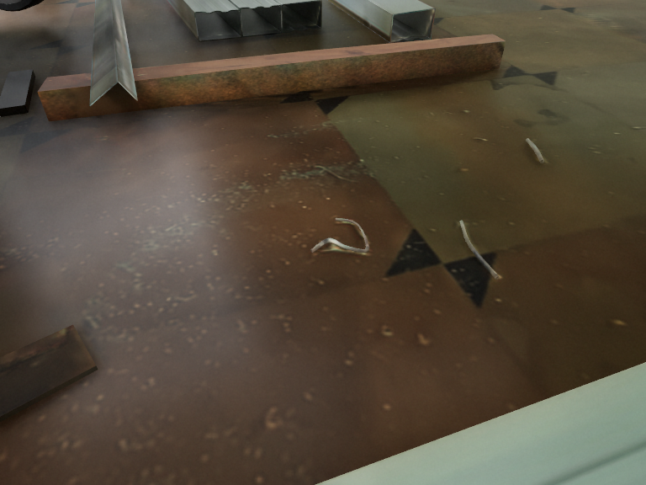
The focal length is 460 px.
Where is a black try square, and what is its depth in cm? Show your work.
Location: (14, 102)
Endpoints: (2, 90), (31, 96)
Apparent size = √((31 - 2)² + (96 - 90)²) = 30 px
Real size ≈ 3.3 cm
Distance from the camera = focal length · real size / apparent size = 460 · 3.3 / 30 = 50.6 cm
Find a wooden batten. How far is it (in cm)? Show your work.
Location: (333, 63)
Endpoints: (40, 100), (503, 48)
Apparent size = √((503 - 40)² + (100 - 48)²) = 466 px
Real size ≈ 56.3 cm
Distance from the camera = focal length · real size / apparent size = 460 · 56.3 / 466 = 55.6 cm
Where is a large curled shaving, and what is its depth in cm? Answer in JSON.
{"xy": [344, 220], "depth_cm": 35.5}
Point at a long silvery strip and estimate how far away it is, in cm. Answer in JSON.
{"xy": [113, 62], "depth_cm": 47.4}
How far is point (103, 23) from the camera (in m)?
0.643
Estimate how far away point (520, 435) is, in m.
0.177
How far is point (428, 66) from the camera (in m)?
0.600
